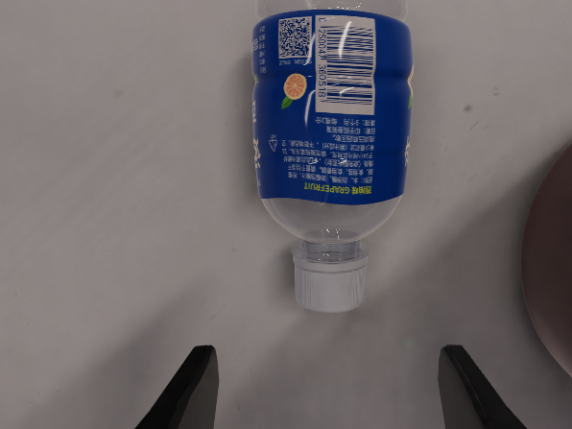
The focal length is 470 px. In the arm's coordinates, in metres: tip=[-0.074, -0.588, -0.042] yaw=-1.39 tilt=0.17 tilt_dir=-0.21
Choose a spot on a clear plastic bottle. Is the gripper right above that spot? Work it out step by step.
Clear plastic bottle: pixel (316, 71)
Going straight down, the gripper lands at: (318, 306)
Error right in the picture ≈ -0.003 m
Error up in the picture ≈ 0.091 m
Picture right, in the arm's axes = (cos(yaw), sin(yaw)) = (cos(-1.39), sin(-1.39)) = (0.180, -0.984)
Picture up, in the arm's axes = (-sin(yaw), cos(yaw)) = (0.984, 0.180)
Move = error right × picture right + error up × picture up = -0.003 × (0.180, -0.984) + 0.091 × (0.984, 0.180) = (0.089, 0.019) m
Target = tip + move = (-0.074, -0.588) + (0.089, 0.019) = (0.015, -0.569) m
Distance to move = √(0.089² + 0.019²) = 0.091 m
Lined up (within 0.02 m)? 0.091 ≥ 0.02, so no
